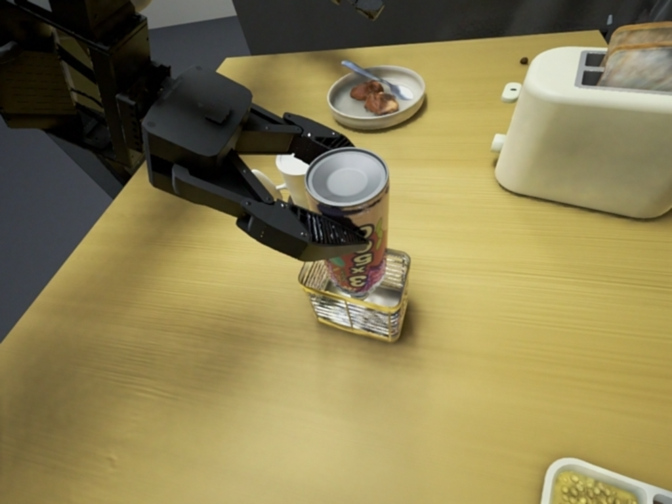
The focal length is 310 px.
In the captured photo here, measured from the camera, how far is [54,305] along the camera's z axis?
1.674 feet

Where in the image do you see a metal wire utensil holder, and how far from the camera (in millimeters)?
(378, 305), 315 millimeters

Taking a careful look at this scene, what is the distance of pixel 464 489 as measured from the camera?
301mm

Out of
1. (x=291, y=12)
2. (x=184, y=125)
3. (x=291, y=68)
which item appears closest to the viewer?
(x=184, y=125)

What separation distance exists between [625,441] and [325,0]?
173.1 cm

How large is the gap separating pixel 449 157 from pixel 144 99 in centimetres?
49.2

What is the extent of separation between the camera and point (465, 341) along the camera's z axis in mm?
380

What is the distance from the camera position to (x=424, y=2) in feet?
4.313

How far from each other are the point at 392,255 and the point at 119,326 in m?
0.416

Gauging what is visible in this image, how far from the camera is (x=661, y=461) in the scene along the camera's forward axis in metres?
0.292

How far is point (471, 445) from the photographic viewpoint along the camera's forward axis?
1.051 ft

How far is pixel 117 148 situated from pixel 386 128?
0.528 meters

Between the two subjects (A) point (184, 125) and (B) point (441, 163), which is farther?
(B) point (441, 163)

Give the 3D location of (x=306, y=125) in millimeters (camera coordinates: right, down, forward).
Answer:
(-24, -106, 263)

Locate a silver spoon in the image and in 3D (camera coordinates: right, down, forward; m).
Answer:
(398, 90), at (0.138, -0.359, 0.699)

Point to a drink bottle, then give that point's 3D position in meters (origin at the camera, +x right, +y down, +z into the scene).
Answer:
[356,189], at (0.015, -0.047, 0.235)

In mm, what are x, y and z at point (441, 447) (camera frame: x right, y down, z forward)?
(108, 202, 323)

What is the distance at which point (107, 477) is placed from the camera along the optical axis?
13.94 inches

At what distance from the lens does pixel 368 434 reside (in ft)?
1.115

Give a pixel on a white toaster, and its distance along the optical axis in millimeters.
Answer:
(597, 157), 397 millimeters

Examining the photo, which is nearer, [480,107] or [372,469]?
[372,469]
